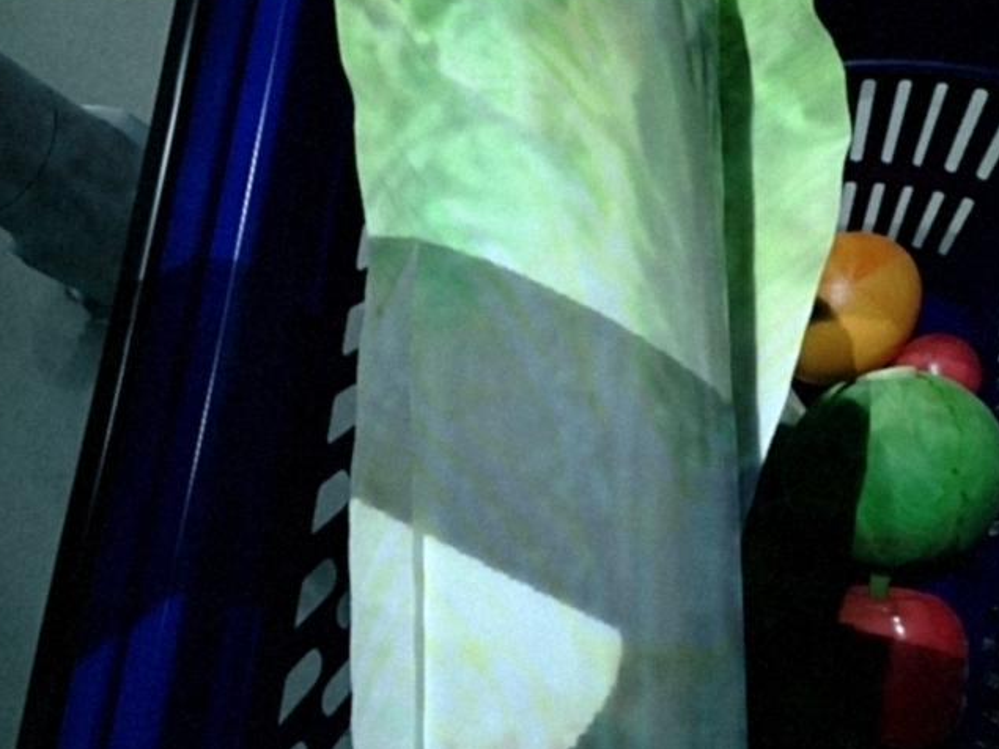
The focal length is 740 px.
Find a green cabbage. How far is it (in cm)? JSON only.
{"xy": [921, 455], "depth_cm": 33.2}
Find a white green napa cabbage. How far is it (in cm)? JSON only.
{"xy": [655, 110], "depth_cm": 12.0}
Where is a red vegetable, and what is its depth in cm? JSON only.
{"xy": [864, 628], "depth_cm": 36.8}
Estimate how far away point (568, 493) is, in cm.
10.9
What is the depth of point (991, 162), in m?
0.467
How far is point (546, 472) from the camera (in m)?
0.109
